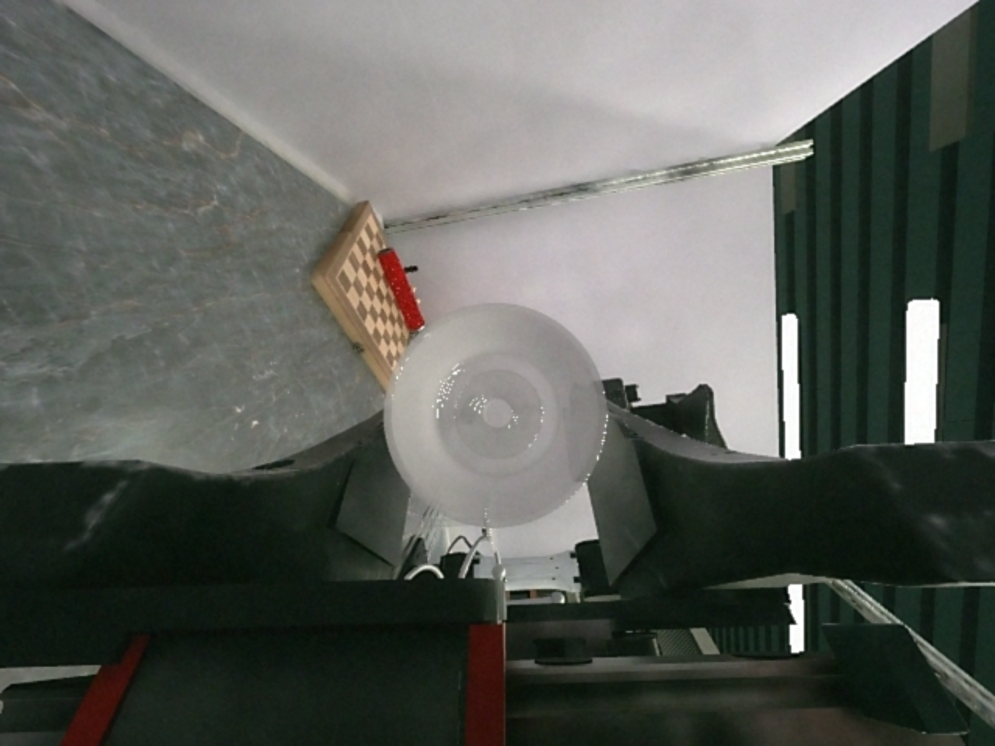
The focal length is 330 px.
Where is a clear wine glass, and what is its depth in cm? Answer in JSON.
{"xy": [484, 370], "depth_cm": 17.2}
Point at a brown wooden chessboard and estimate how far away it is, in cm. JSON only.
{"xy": [361, 277], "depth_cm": 60.2}
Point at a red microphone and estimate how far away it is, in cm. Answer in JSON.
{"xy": [391, 266], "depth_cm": 68.3}
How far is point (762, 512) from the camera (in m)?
0.05
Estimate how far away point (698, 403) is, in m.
0.27
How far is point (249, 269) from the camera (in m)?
0.39
